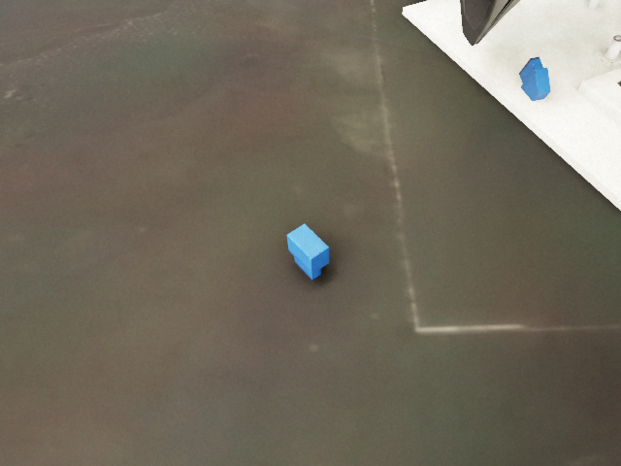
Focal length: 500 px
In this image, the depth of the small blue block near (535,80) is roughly 0.352 metres.
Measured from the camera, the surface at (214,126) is 0.367 metres away.
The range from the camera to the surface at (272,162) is 0.342 metres.
